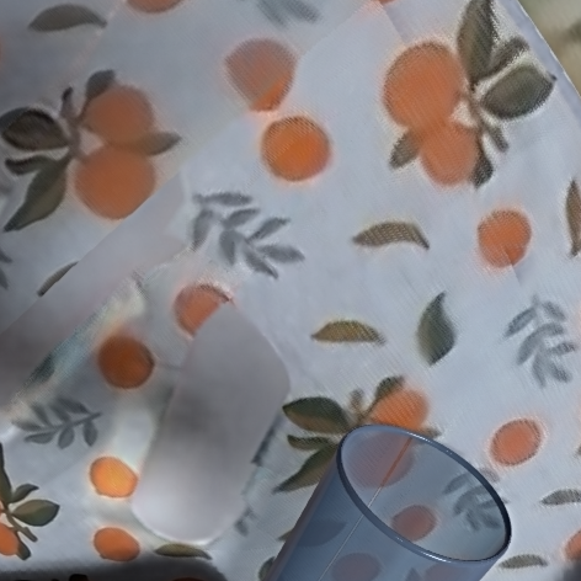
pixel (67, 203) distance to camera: 194 mm.
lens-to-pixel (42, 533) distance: 243 mm.
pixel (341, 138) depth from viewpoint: 187 mm.
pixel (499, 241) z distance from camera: 197 mm.
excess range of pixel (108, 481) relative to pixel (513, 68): 54 mm.
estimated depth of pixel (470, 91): 181 mm.
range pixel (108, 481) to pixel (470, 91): 197 mm.
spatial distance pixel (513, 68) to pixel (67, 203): 152 mm.
